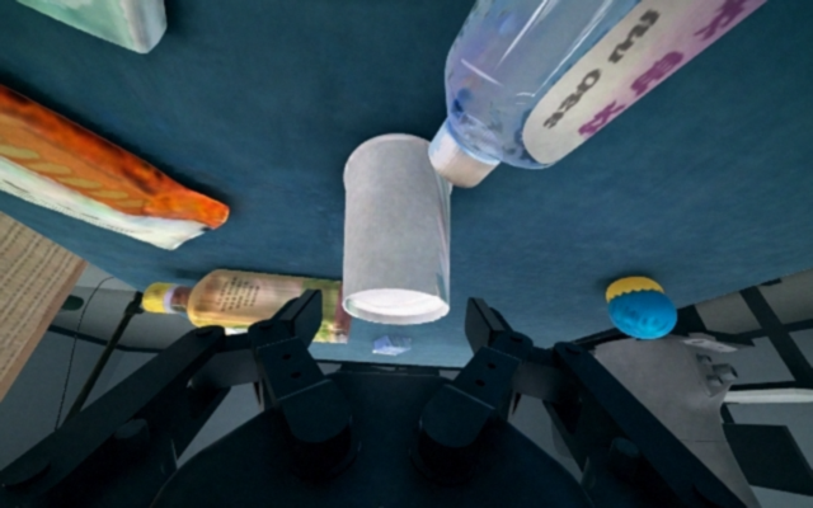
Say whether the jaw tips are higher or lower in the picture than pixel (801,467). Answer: higher
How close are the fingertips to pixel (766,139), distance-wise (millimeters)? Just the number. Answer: 212
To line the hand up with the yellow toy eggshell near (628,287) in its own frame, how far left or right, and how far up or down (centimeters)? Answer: 22.5 to the right, then 3.1 down
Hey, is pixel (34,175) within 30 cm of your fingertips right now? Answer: yes
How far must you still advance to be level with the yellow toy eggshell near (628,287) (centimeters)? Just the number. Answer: 10.5
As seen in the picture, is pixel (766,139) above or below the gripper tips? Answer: above
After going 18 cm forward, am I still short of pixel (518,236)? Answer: no
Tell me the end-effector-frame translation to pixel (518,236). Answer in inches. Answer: 3.9 to the right, then 1.0 up, then 3.0 forward
